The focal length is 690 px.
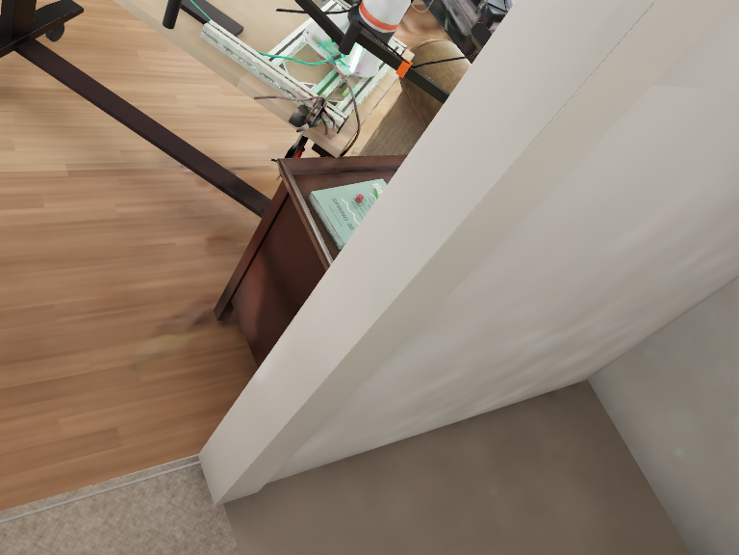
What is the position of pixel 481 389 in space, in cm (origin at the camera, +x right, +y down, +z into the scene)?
(33.5, 33.5, 206.1)

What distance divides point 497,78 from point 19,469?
1.481 metres

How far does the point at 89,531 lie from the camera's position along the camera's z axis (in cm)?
166.6

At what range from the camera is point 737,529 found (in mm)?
2342

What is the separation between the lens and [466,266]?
1.095 metres

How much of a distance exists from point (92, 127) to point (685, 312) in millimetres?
2141

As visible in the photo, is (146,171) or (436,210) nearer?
(436,210)

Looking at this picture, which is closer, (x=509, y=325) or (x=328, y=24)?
(x=328, y=24)

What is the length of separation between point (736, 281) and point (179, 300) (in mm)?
1790

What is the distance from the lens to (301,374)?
1.365 metres

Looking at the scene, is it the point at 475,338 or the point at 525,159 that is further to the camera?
the point at 475,338

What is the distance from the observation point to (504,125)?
86.6cm

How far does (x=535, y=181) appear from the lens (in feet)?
3.058

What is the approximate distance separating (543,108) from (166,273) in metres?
1.613

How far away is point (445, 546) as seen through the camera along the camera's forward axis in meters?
2.069

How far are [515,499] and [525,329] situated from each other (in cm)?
87.7

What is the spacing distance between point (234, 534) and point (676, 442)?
5.288 feet

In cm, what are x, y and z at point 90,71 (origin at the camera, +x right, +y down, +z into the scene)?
(-101.3, -74.7, 251.1)

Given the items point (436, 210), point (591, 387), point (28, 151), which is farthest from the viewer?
point (591, 387)

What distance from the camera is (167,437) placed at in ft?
6.182

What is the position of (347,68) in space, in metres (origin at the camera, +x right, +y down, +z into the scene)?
(-0.057, -0.553, 1.832)

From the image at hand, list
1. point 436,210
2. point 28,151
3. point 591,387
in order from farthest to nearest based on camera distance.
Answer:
point 591,387 → point 28,151 → point 436,210

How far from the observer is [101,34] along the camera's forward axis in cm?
264.4
